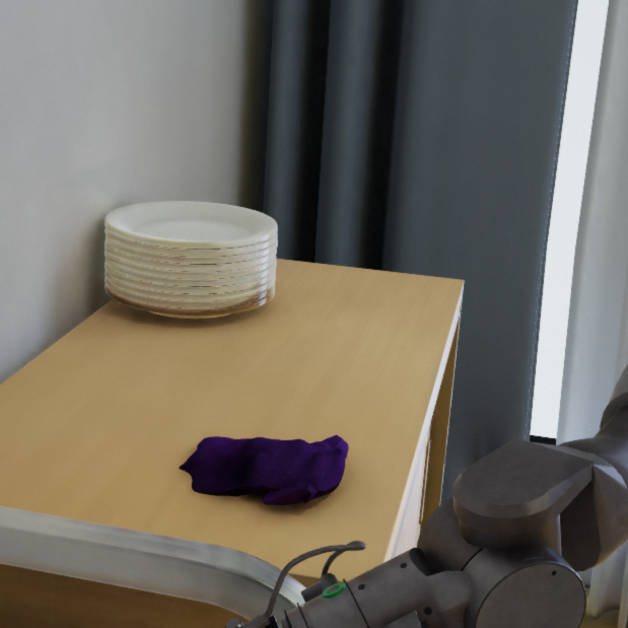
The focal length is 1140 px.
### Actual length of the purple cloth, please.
~130 mm

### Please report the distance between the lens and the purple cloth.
~882 mm

